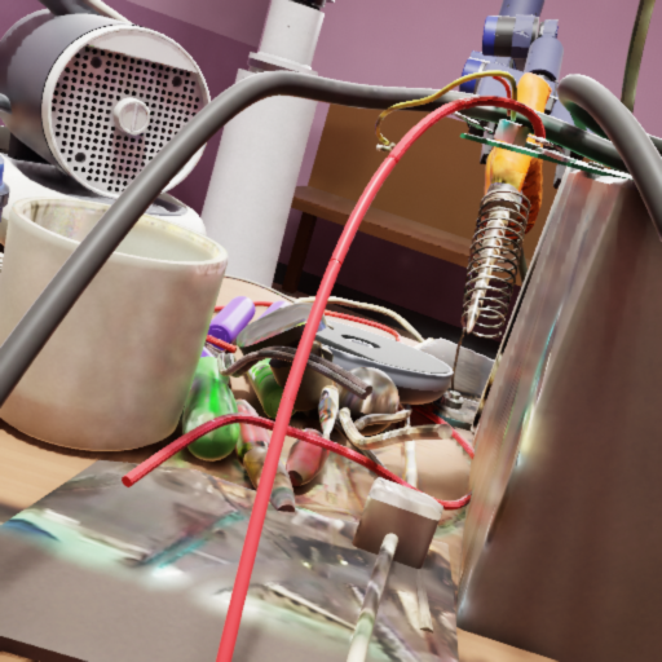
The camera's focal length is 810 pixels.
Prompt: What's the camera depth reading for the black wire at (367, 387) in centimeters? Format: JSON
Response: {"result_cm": 25.1}

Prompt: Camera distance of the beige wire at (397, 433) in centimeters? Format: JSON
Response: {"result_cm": 27.2}

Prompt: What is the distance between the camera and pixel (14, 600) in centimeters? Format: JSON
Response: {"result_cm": 20.2}

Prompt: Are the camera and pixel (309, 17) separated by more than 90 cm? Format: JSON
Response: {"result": true}

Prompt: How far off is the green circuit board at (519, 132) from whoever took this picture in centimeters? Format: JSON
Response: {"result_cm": 28.3}

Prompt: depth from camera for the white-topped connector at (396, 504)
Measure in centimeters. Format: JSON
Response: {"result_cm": 26.6}

